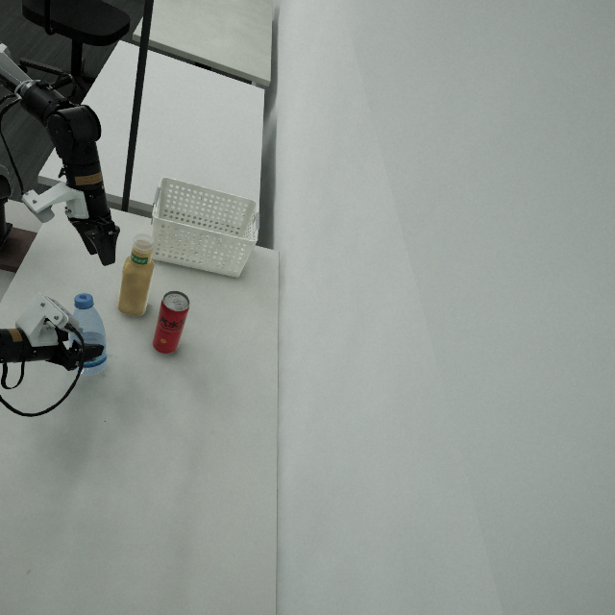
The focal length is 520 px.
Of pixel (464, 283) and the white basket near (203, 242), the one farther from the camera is the white basket near (203, 242).
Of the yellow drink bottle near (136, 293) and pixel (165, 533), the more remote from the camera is the yellow drink bottle near (136, 293).
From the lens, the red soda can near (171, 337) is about 108.0 centimetres away.
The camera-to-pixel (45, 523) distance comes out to 82.5 centimetres.
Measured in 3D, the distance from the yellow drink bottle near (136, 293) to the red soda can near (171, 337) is 12.9 centimetres.
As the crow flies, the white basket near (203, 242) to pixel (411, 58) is 65.5 centimetres.
